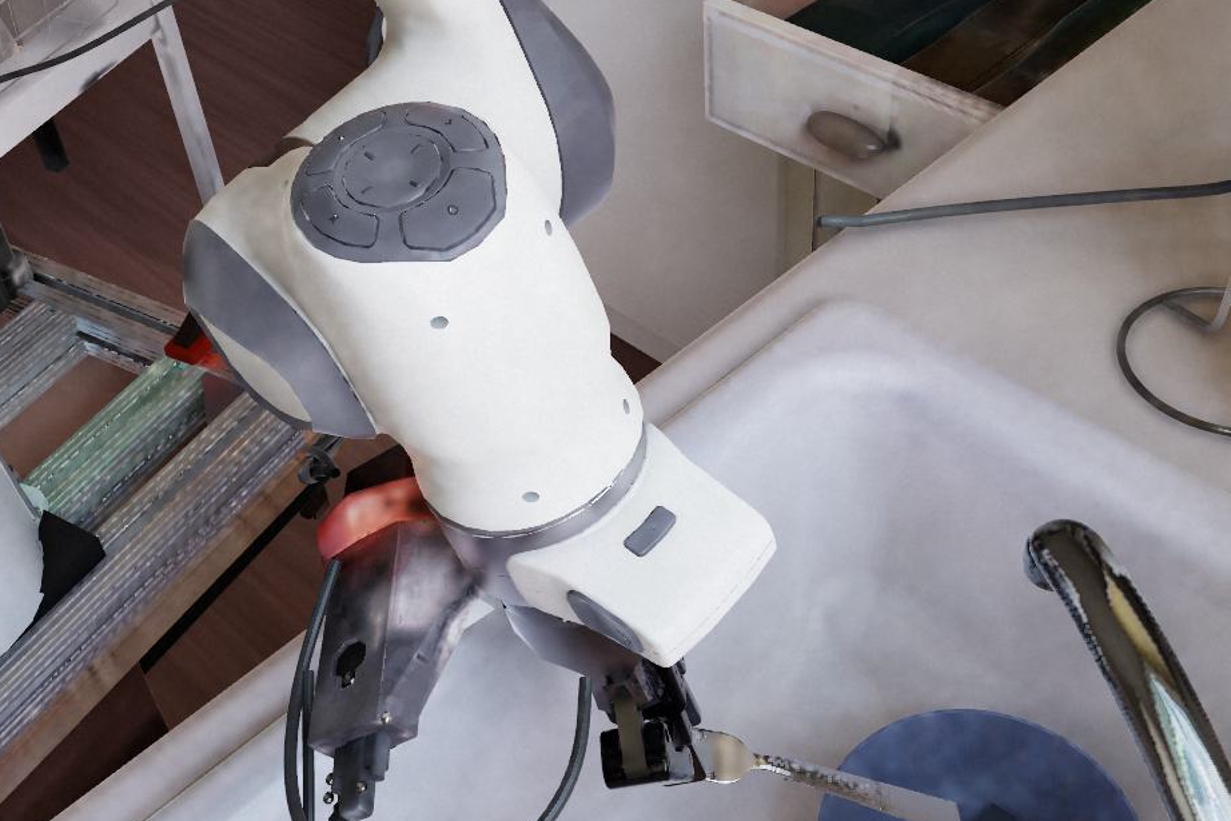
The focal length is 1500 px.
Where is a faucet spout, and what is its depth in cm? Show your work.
Pixel: (1107, 600)
Opposite edges: (1126, 724), (1193, 688)
Apparent size = sqrt((1193 - 1126)^2 + (724 - 688)^2) = 76 px
Physical size: about 2.8 cm
Depth = focal length * physical size / apparent size = 1500 * 2.8 / 76 = 55.3 cm
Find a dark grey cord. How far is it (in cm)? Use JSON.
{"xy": [975, 207], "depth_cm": 95.4}
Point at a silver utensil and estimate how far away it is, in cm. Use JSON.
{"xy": [899, 801], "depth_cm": 73.7}
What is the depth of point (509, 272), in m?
0.449
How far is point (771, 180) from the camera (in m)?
1.733
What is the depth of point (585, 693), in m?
0.532
